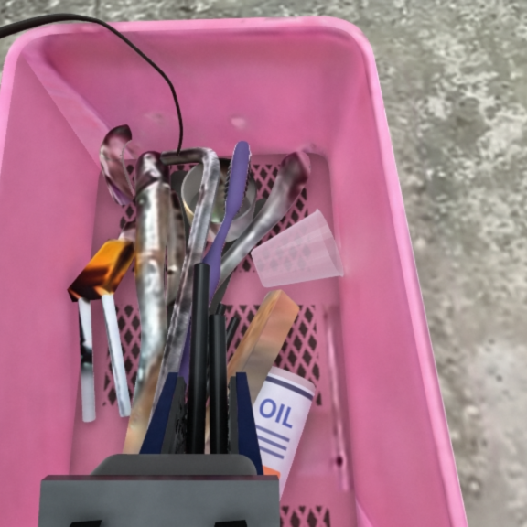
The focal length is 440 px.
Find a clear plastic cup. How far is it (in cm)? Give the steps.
Position in the image: (295, 252)
Endpoints: (255, 267), (334, 241)
Span in pixels = √((334 - 255)² + (267 - 241)²) = 83 px
True span ≈ 5.6 cm
Distance from the camera = focal length × true span / span in pixels = 440 × 5.6 / 83 = 29.7 cm
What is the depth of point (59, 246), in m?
0.276
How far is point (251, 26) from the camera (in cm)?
25.4
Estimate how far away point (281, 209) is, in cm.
32.6
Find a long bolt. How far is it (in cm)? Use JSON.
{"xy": [194, 403], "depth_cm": 16.0}
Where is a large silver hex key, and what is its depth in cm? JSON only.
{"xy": [184, 291], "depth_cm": 28.1}
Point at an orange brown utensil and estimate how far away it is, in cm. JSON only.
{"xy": [114, 261], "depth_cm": 30.2}
